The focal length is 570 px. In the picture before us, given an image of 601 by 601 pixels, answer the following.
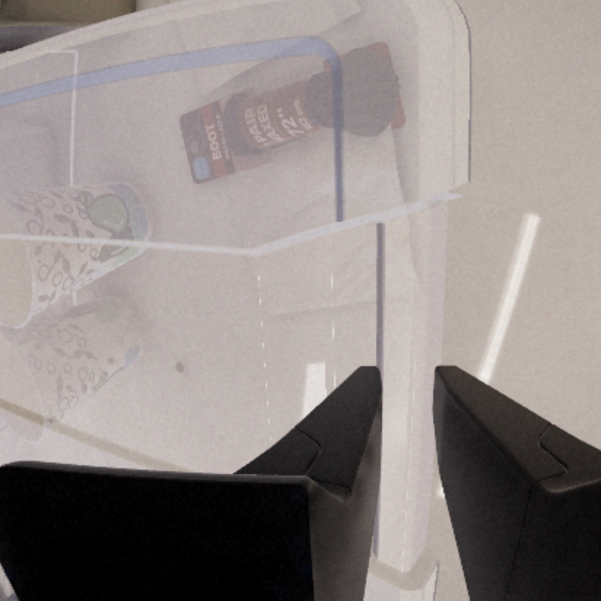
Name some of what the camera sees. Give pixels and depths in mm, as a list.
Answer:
- grey square napkin holder (40, 9): 283 mm

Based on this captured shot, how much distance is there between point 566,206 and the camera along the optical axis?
249 mm

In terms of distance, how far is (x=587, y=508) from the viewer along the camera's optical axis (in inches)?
1.73

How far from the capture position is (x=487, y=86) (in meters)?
0.25

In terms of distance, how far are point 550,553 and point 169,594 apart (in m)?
0.04

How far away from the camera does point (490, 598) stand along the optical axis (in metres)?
0.07

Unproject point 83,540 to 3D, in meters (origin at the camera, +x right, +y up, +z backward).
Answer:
(-0.018, -0.019, -0.040)

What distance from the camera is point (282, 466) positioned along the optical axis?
0.213ft

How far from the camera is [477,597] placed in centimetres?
7.5

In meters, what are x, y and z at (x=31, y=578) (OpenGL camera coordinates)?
(-0.025, -0.025, -0.043)

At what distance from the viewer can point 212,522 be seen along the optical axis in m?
0.04

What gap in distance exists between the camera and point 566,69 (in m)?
0.23
